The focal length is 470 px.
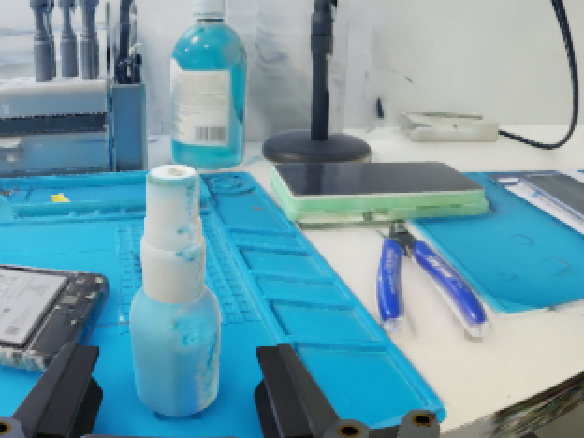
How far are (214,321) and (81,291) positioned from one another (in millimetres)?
97

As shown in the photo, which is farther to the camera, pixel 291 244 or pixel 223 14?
pixel 223 14

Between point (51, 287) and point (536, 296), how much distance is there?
266mm

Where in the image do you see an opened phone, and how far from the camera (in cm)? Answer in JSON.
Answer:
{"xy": [6, 296], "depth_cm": 20.0}

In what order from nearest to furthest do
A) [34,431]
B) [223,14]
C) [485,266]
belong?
1. [34,431]
2. [485,266]
3. [223,14]

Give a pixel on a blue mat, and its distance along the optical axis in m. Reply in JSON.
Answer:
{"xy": [493, 257], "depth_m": 0.299}

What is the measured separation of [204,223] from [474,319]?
189 millimetres

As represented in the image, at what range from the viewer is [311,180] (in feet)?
1.152

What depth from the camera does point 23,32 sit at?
1.344ft

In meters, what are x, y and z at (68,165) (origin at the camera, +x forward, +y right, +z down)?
(0.371, -0.190, -0.044)

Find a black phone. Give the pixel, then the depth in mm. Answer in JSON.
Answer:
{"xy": [380, 180], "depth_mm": 362}

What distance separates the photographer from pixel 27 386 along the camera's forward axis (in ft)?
0.531

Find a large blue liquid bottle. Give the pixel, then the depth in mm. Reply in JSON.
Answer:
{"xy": [212, 94], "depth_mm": 403}

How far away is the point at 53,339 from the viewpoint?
0.178 metres

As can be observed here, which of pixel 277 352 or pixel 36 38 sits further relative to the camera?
pixel 36 38

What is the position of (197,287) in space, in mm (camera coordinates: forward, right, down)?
(149, -30, 22)

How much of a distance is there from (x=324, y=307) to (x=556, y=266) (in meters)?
0.170

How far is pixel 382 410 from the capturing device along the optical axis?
0.176 m

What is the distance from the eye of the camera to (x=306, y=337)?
21.1 centimetres

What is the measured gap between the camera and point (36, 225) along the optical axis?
0.968 ft

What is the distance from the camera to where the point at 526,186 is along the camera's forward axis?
414 mm
